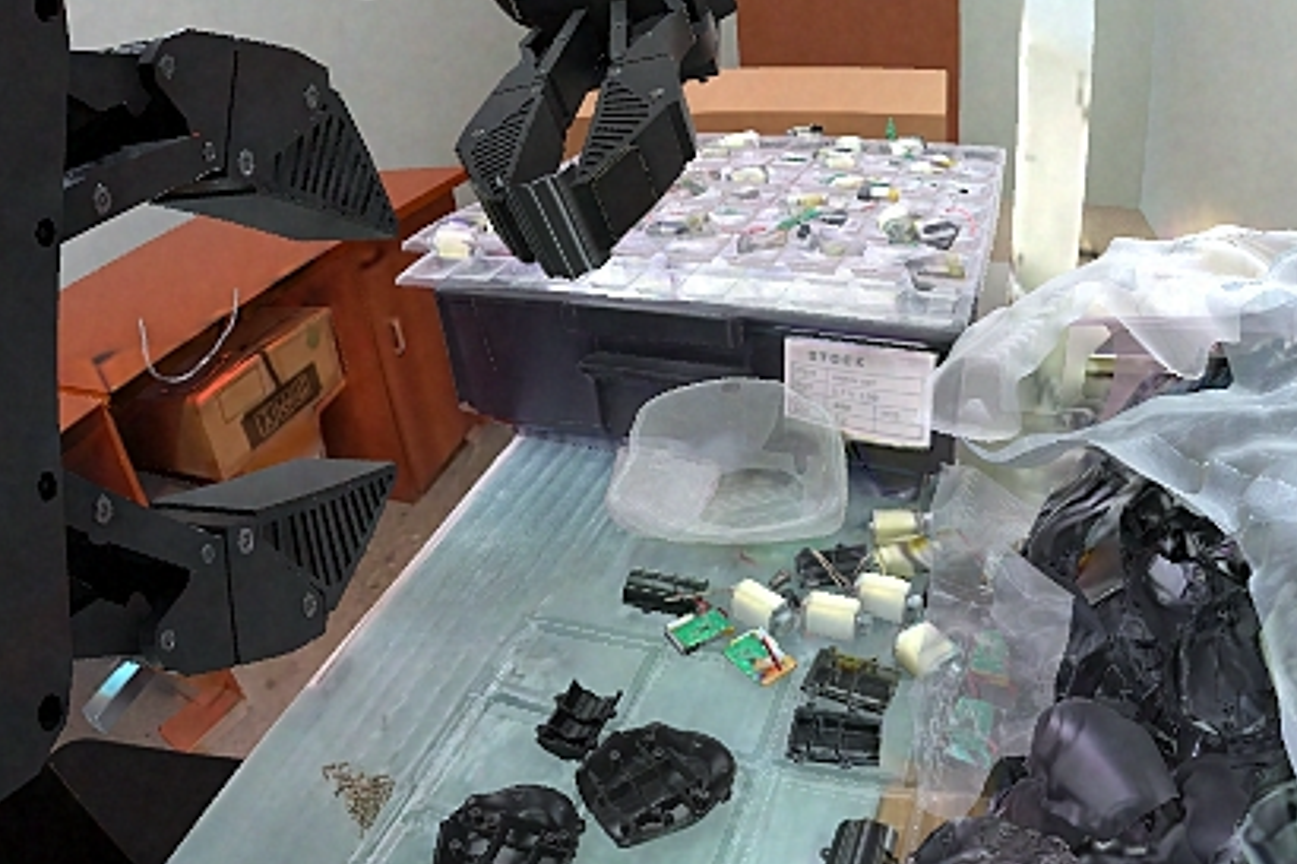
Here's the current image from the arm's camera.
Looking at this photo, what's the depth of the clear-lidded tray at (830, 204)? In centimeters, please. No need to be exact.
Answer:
57 cm
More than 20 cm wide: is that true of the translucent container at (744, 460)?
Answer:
nope
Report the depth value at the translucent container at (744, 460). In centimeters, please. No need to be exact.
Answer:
47 cm
